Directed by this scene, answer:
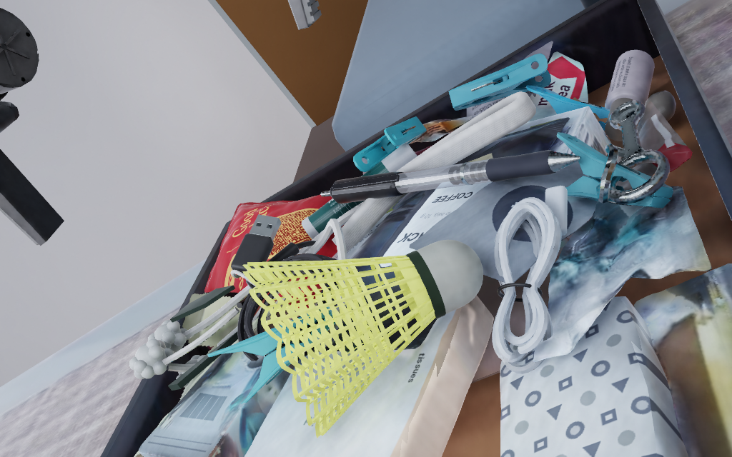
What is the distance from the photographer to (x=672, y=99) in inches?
14.64

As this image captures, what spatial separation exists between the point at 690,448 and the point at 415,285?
101 mm

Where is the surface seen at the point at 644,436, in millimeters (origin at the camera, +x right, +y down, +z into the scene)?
(79, 59, 217)

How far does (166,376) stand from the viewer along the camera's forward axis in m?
0.447

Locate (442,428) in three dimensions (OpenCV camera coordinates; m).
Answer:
(0.027, 0.072, 0.273)

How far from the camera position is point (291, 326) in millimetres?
251

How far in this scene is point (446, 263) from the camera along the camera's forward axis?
27.3 cm

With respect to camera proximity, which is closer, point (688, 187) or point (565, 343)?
point (565, 343)

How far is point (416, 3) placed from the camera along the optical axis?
85.86 inches

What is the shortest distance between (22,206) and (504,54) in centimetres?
139.7

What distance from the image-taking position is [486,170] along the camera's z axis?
32.5cm

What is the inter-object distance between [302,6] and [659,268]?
0.597 feet

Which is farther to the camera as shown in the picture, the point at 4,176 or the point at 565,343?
the point at 4,176

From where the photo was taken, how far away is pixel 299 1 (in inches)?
12.96

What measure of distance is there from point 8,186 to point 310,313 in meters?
0.202

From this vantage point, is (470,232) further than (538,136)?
No

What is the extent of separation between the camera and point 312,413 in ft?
0.983

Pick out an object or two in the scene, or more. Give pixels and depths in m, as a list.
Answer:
- blue clothes peg (472, 91): 0.425 m
- white coiled cable (539, 328): 0.257 m
- pen (460, 173): 0.335 m
- yellow shuttlecock (453, 269): 0.272 m
